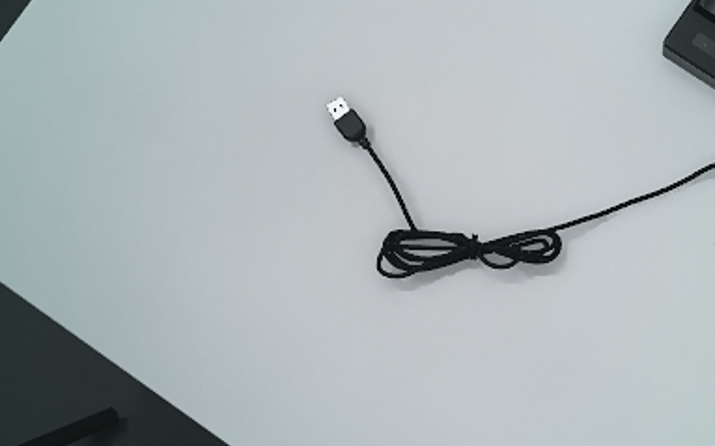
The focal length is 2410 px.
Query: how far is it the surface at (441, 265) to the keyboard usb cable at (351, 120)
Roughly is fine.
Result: 0.1 m
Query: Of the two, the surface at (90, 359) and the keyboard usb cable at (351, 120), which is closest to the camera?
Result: the keyboard usb cable at (351, 120)
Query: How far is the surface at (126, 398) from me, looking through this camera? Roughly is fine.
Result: 2.3 m
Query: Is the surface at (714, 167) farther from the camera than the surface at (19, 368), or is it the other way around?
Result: the surface at (19, 368)
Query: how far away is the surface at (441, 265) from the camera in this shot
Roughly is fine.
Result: 1.5 m
